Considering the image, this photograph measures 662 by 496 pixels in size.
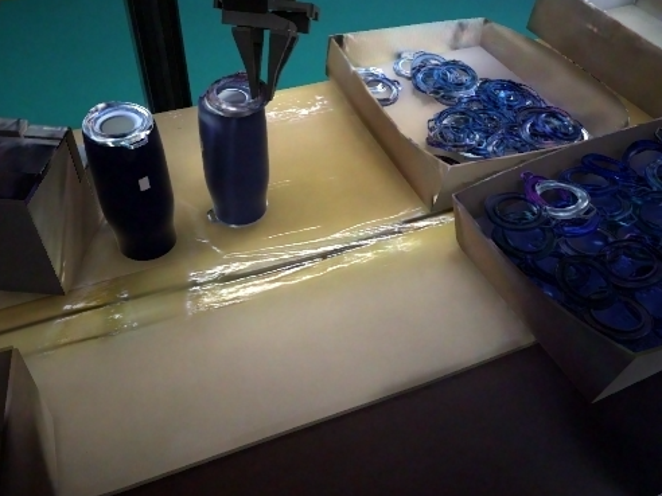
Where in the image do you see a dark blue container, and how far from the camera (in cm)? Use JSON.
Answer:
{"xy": [127, 191], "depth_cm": 64.1}

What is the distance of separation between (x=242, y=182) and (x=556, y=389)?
41.2cm

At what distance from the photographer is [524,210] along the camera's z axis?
758 mm

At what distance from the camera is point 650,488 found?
0.576m

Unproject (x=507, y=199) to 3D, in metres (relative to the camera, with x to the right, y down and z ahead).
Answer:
(0.216, -0.059, 0.744)

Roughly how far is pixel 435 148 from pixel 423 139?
2.7 cm

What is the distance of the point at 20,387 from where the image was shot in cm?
52.0

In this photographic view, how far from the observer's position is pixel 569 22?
1.082 metres

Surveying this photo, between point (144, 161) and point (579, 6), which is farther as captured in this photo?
point (579, 6)

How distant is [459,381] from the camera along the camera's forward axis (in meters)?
0.645

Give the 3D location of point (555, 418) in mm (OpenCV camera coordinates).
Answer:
(226, 172, 620)

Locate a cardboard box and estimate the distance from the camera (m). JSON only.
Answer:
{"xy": [606, 374], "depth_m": 0.599}

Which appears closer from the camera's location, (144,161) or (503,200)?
(144,161)

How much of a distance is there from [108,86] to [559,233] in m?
2.025

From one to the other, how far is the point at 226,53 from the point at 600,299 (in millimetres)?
2166

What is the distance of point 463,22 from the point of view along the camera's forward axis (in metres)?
1.085

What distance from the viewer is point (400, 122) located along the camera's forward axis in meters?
0.938

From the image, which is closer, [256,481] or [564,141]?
[256,481]

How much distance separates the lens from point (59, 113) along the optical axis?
7.098 feet
